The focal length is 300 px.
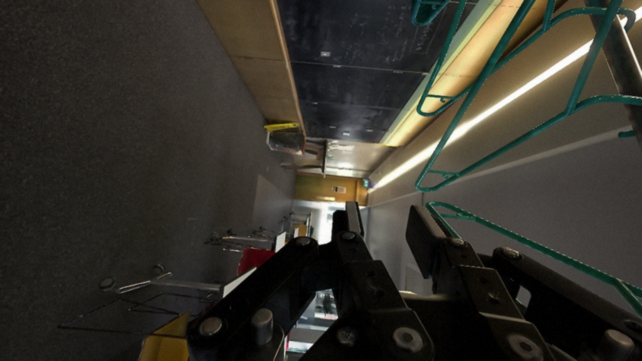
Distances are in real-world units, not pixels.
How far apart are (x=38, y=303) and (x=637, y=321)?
6.215 feet

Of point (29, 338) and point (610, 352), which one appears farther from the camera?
point (29, 338)

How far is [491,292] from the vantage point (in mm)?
87

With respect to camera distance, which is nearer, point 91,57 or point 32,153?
point 32,153

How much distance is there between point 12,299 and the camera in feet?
3.958

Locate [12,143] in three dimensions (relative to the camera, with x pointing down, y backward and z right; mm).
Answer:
(-144, -1151, -1190)

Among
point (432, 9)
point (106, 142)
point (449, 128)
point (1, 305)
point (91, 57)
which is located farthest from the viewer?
point (106, 142)

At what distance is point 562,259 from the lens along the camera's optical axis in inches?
12.23

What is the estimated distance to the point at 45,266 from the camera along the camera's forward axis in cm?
133.8

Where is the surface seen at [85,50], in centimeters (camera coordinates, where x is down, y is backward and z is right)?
(-62.7, -143.7, -113.5)

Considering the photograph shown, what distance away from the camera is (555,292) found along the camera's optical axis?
9.6 centimetres

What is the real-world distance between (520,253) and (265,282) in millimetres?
98

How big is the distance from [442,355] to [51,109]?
5.729 feet

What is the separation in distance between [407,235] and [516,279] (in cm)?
6.1

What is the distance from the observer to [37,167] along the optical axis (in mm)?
1259

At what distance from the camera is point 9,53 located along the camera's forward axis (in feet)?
3.633

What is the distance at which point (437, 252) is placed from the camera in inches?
4.88

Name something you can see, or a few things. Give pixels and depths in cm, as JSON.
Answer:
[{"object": "green hanger", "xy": [628, 99], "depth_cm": 32.0}]
